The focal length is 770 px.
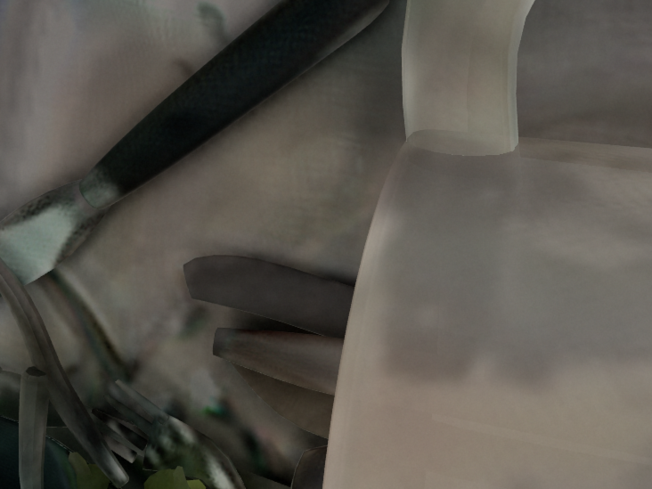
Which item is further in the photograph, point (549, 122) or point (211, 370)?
point (211, 370)

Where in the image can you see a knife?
[65,215]

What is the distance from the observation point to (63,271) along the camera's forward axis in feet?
0.78

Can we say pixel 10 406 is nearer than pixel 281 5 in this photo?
No

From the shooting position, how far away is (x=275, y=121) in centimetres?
21.3

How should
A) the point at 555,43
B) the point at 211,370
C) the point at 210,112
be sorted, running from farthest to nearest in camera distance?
the point at 211,370 > the point at 210,112 > the point at 555,43

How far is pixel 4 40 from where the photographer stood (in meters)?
0.23

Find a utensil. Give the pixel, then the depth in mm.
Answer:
(310, 365), 207 mm

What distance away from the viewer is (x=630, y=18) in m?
0.18

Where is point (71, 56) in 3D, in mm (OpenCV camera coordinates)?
(-75, -56, 229)

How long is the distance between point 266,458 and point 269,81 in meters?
0.11

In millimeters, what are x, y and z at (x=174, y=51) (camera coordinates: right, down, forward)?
(-43, -55, 219)

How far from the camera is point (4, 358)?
0.817 feet

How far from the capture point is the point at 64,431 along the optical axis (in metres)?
0.25

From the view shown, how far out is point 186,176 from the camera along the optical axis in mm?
224

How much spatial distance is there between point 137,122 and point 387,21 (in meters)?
0.08

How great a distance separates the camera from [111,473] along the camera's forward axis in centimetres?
20.2

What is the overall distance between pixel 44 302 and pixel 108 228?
0.110ft

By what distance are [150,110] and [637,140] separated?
0.13m
